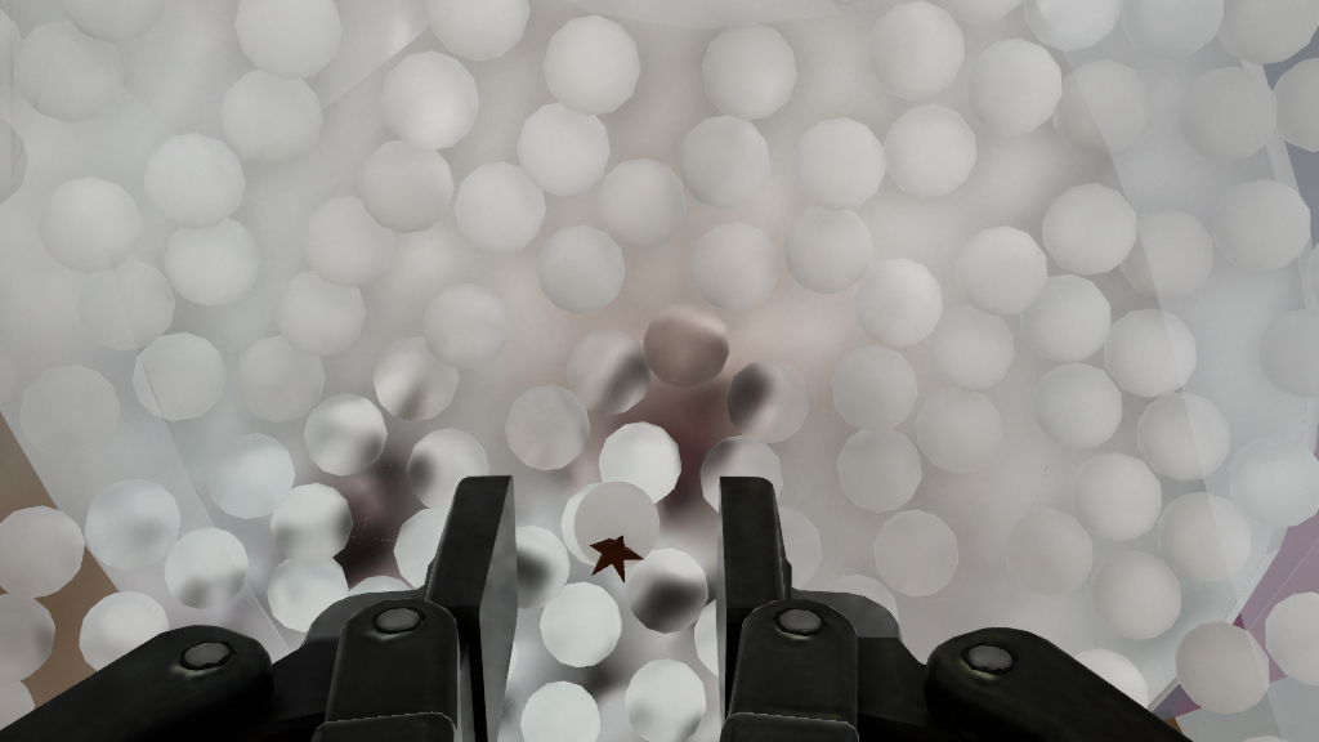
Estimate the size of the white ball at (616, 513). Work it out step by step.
Real size ≈ 1.3 cm
Edges: (616, 481), (616, 570)
Apparent size = 570 − 481 = 89 px
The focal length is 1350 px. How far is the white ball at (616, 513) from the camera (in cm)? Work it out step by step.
Distance = focal length × real size / apparent size = 1350 × 1.3 / 89 = 19.7 cm
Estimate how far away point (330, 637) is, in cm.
14.4
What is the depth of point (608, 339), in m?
0.192
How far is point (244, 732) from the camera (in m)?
0.129
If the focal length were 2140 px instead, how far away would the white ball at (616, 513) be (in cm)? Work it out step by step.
Distance = focal length × real size / apparent size = 2140 × 1.3 / 89 = 31.3 cm
